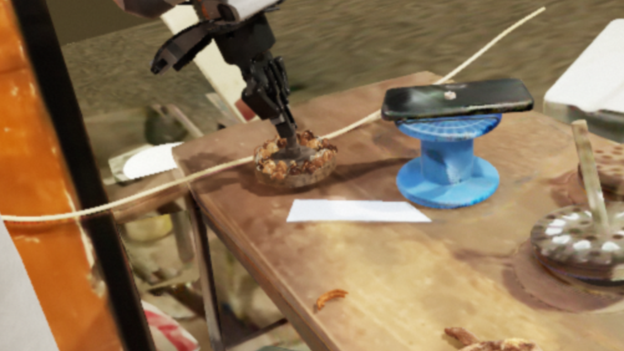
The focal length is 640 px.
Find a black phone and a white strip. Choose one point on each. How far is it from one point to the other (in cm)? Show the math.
Black phone: at (409, 102), depth: about 81.8 cm
White strip: at (394, 208), depth: about 82.6 cm
Offset across the image: about 13.8 cm
Depth offset = 82.6 - 81.8 = 0.8 cm
Straight-line distance = sqrt(offset across the image^2 + depth offset^2) = sqrt(13.8^2 + 0.8^2) = 13.8 cm
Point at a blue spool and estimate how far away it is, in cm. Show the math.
Pixel: (460, 179)
Edge pixels: (447, 117), (451, 209)
Span in pixels = sqrt((451 - 447)^2 + (209 - 117)^2) = 92 px
Real span: about 11.7 cm
Depth = focal length * real span / span in pixels = 640 * 11.7 / 92 = 81.4 cm
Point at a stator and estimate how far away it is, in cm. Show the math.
Pixel: (297, 152)
Edge pixels: (260, 181), (327, 138)
Span in pixels = sqrt((327 - 260)^2 + (181 - 138)^2) = 80 px
Real span: about 11.9 cm
Depth = focal length * real span / span in pixels = 640 * 11.9 / 80 = 95.2 cm
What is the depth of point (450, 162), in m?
0.815
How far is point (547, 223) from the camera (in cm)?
71.0
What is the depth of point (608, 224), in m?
0.662
